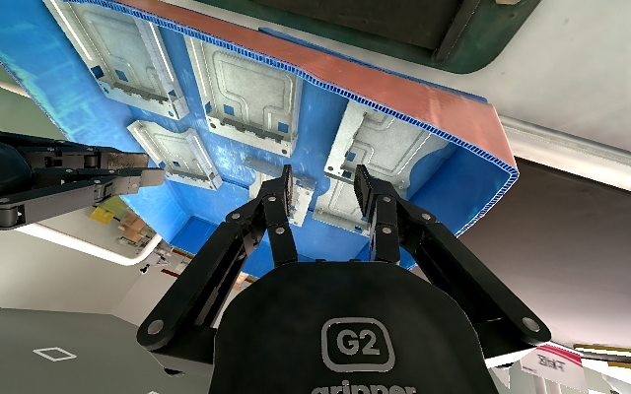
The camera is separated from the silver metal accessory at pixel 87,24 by 24 cm.
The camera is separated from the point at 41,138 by 20 cm.
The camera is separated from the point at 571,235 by 29 cm.
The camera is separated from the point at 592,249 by 30 cm.
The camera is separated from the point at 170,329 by 6 cm.
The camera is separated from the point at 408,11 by 29 cm.
